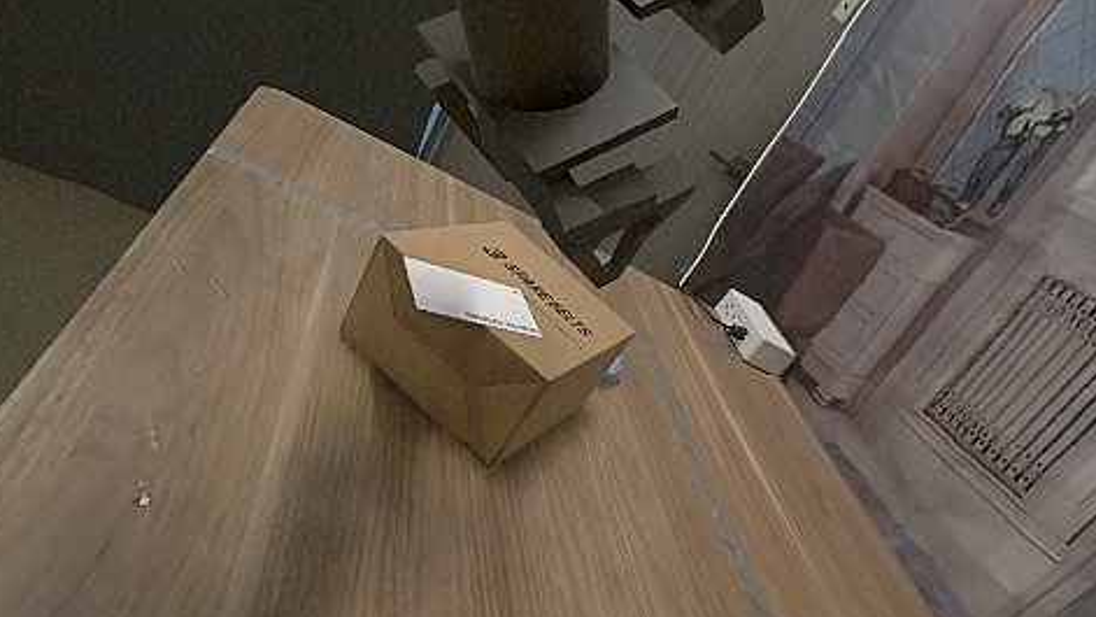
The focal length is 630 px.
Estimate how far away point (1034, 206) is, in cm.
68.4
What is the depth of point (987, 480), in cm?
64.6
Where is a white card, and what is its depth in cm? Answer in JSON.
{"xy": [440, 292], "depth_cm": 39.8}
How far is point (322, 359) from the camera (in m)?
0.423
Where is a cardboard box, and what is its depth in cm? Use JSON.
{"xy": [457, 364], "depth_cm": 41.7}
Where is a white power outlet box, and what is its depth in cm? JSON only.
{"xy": [762, 343], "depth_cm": 88.6}
